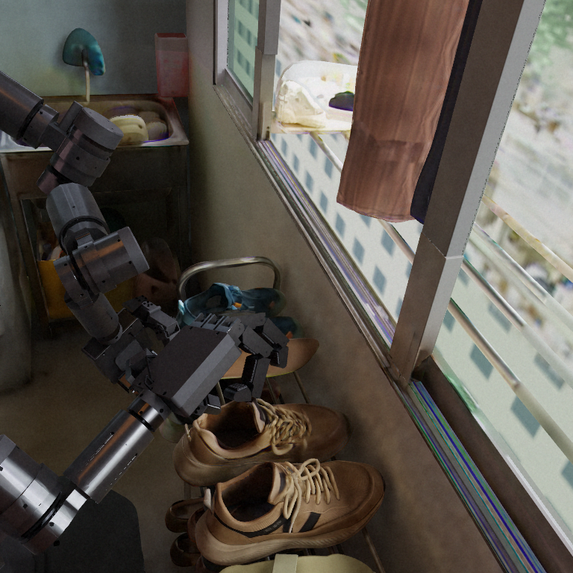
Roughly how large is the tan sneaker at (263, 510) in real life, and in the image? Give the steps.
Physical size ≈ 28.6 cm
Endpoints: (196, 524), (385, 486)
Size in pixels = √((385 - 196)² + (524 - 486)²) = 193 px
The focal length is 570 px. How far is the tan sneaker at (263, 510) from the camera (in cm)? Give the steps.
Distance from the camera = focal length × physical size / size in pixels = 570 × 28.6 / 193 = 84.5 cm
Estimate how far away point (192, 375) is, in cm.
63.0
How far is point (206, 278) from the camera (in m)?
2.372
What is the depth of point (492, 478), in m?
0.689
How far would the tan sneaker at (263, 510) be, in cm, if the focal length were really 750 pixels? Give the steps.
Distance from the camera = focal length × physical size / size in pixels = 750 × 28.6 / 193 = 111.1 cm
